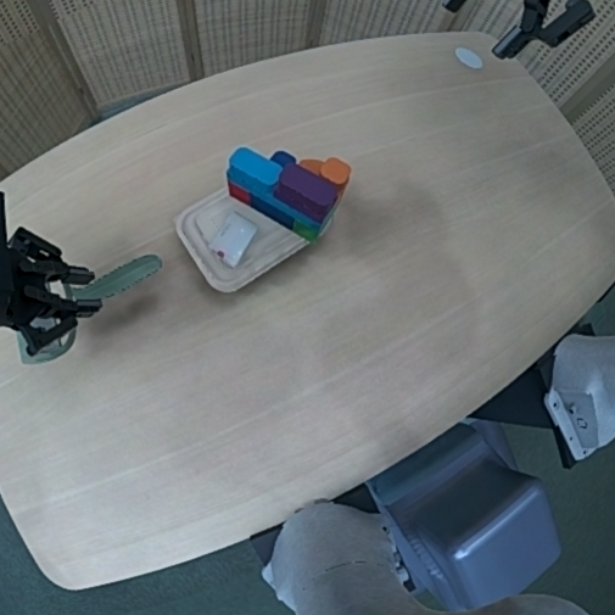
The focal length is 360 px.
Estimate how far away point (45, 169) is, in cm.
50.2
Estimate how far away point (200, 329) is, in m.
0.47
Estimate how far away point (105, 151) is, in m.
0.51
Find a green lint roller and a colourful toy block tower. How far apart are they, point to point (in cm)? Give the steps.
Green lint roller: at (100, 289), depth ≈ 38.8 cm
Colourful toy block tower: at (281, 201), depth ≈ 38.3 cm
Gap in the image plane ≈ 23.2 cm
Depth gap = 38.8 − 38.3 = 0.5 cm
Straight-line distance = √(gap in the image plane² + depth gap²) = √(23.2² + 0.5²) = 23.2 cm
